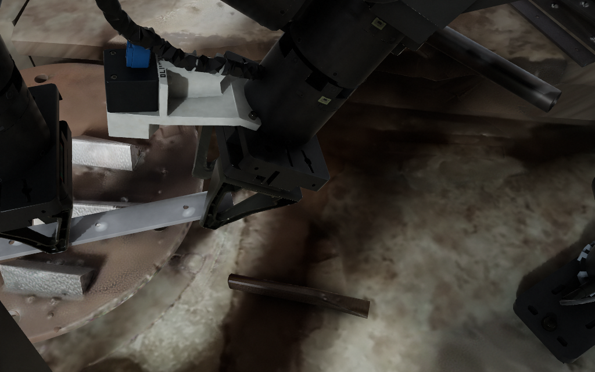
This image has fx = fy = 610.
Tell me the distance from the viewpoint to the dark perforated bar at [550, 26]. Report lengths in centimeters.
65.9 cm
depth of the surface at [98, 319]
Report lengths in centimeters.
57.7 cm
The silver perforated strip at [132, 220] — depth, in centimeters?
44.9 cm
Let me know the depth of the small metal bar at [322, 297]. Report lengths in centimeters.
56.9 cm
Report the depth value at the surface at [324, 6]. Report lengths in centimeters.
33.7 cm
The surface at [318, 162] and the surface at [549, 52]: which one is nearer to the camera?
The surface at [318, 162]
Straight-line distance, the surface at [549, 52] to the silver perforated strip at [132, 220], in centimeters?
46.3 cm
